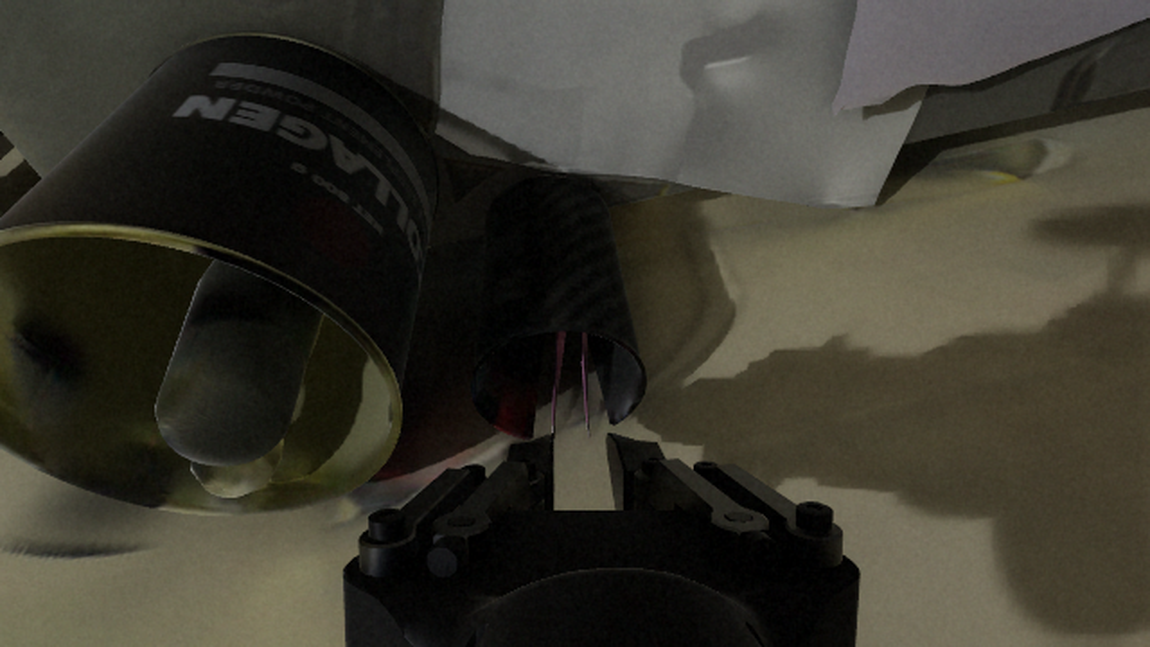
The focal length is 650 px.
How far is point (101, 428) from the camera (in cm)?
23.9
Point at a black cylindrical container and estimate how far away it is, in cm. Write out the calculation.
Pixel: (561, 236)
Endpoints: (478, 317), (626, 292)
Span in pixels = sqrt((626 - 478)^2 + (317 - 292)^2) = 150 px
Actual span: about 6.2 cm
Depth = focal length * actual span / span in pixels = 650 * 6.2 / 150 = 26.9 cm
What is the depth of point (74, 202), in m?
0.168
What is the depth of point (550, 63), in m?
0.272
